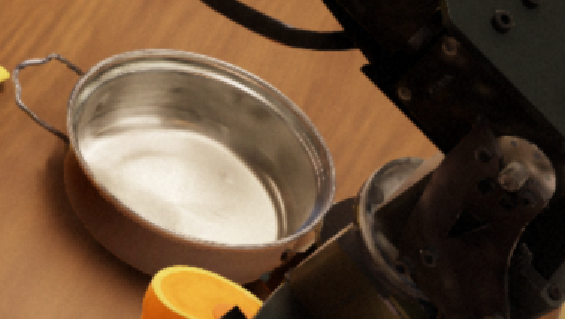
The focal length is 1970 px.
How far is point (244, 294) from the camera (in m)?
0.63
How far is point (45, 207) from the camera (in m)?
0.68
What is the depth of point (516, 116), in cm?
45.7
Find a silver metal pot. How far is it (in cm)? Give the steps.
Location: (233, 155)
Endpoints: (64, 166), (334, 166)
Size in pixels = 334 − 64 = 270 px
Actual size ≈ 9.7 cm
Distance from the camera = focal length × actual size / size in pixels = 1970 × 9.7 / 270 = 70.8 cm
